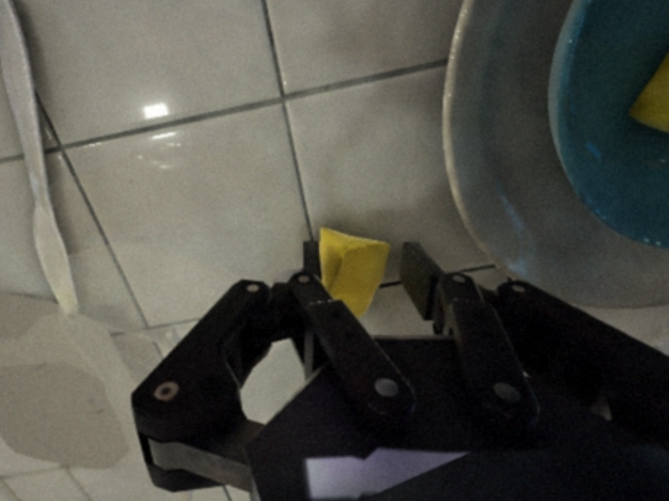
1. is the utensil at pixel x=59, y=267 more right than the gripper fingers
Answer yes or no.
No.
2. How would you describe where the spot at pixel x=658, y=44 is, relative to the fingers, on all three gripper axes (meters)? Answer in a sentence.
The fingertips need to go 0.123 m right, 0.098 m up and 0.005 m forward.
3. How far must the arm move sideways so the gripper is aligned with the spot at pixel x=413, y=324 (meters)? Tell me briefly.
0.043 m right.
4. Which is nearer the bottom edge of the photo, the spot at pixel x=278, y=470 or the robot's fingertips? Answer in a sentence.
The spot at pixel x=278, y=470 is closer to the bottom edge than the robot's fingertips.
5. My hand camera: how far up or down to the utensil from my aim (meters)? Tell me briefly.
Moving 0.008 m down aligns it.
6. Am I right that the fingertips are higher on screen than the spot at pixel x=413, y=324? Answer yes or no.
Yes.
